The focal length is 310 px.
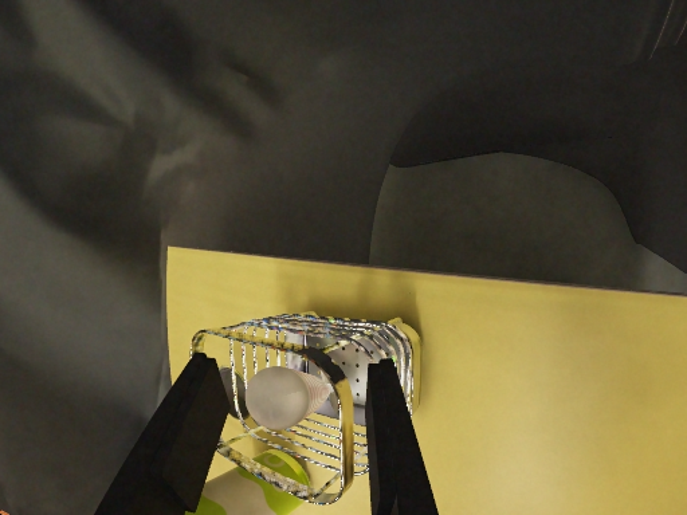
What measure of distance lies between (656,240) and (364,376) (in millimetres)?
921

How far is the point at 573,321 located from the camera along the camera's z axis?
0.142 meters

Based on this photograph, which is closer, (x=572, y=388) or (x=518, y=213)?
(x=572, y=388)

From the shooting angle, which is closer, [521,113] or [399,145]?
[521,113]

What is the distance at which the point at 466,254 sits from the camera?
34.30 inches

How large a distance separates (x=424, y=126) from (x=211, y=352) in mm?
901

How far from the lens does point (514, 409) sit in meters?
0.157

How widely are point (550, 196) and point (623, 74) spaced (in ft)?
1.633

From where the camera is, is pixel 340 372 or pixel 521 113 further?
pixel 521 113

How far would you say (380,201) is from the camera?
3.351 ft

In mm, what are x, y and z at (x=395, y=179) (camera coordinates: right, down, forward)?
(169, -257, 993)

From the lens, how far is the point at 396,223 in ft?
3.251

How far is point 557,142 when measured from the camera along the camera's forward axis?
70.2 centimetres

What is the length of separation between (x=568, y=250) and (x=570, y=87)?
1.605 ft

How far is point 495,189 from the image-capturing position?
822 millimetres

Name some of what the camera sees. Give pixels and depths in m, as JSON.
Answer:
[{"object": "silver wire utensil holder", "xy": [295, 341], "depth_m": 0.230}]

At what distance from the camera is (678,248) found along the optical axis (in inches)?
20.01

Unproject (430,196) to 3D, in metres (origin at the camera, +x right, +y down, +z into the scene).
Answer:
(0.268, -0.189, 0.931)
